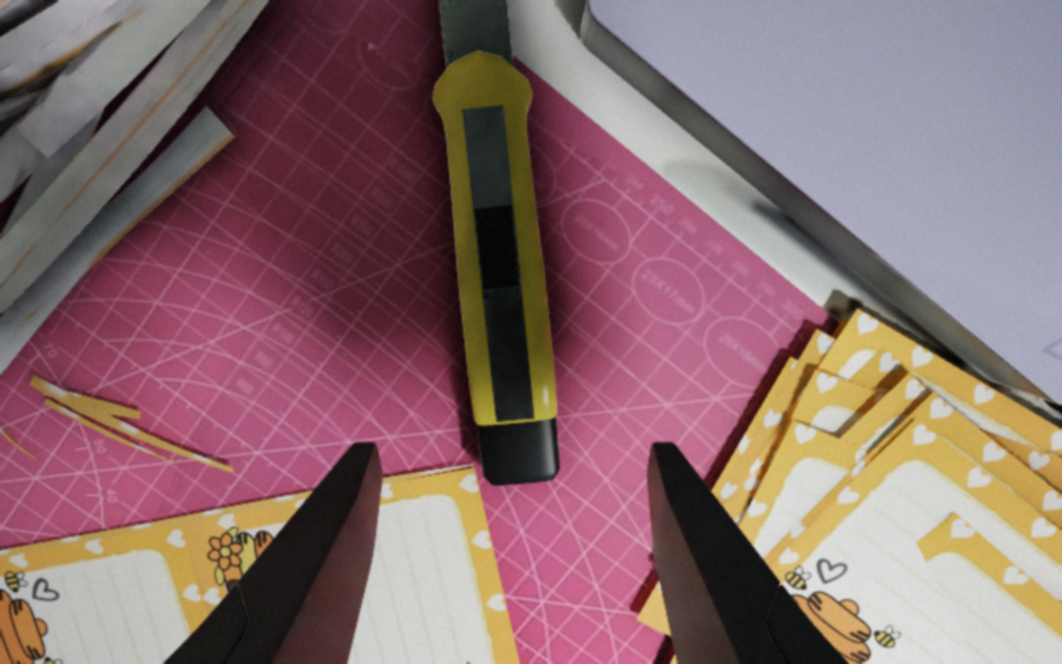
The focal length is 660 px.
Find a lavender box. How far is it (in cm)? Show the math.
Position in the image: (728, 154)
Edge pixels: (582, 21), (1012, 388)
Size in the image = sqrt((1012 - 582)**2 + (388 - 21)**2) = 565 px
Real size ~ 15.9 cm
Depth = focal length * real size / size in the image = 660 * 15.9 / 565 = 18.6 cm
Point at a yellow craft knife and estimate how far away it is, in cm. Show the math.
Position in the image: (504, 310)
Edge pixels: (453, 213), (536, 207)
Size in the image = sqrt((536 - 453)**2 + (213 - 207)**2) = 83 px
Real size ~ 2.3 cm
Depth = focal length * real size / size in the image = 660 * 2.3 / 83 = 18.3 cm
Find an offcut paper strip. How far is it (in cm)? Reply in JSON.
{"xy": [130, 150], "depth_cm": 18.2}
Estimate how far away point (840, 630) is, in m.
0.201
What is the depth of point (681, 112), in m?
0.179
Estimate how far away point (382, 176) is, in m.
0.192
